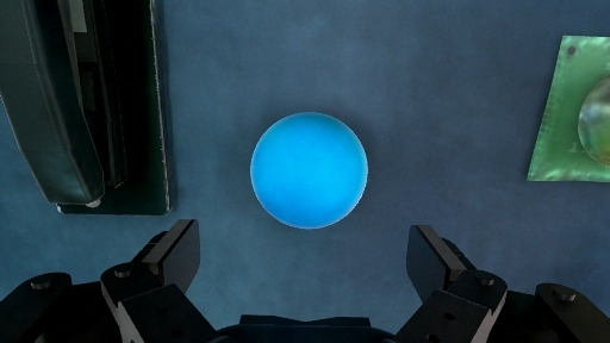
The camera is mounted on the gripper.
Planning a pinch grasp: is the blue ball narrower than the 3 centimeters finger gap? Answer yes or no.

No

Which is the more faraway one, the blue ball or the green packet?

green packet

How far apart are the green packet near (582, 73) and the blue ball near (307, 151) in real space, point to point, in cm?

17.5

